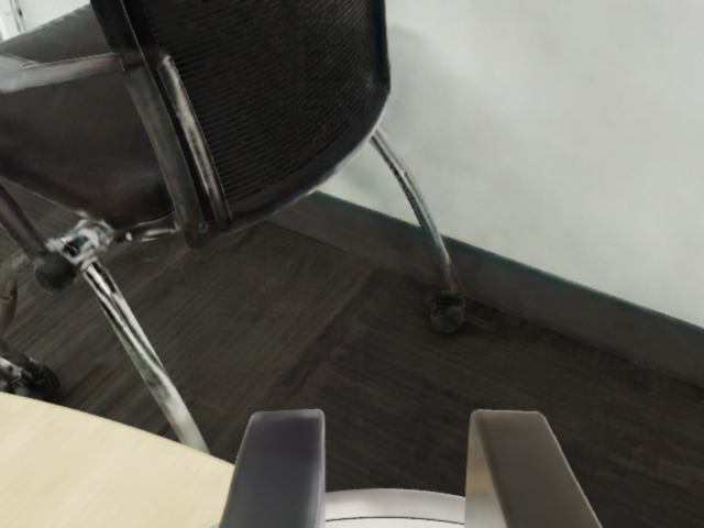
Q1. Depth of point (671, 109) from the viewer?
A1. 40.4 inches

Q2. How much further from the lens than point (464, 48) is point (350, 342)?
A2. 8.0 inches

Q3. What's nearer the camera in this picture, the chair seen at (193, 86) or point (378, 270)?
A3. the chair seen at (193, 86)

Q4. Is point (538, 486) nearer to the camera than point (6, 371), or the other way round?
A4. point (538, 486)

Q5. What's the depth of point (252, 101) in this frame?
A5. 31.3 inches

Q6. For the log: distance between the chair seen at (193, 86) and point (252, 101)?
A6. 2.8 inches

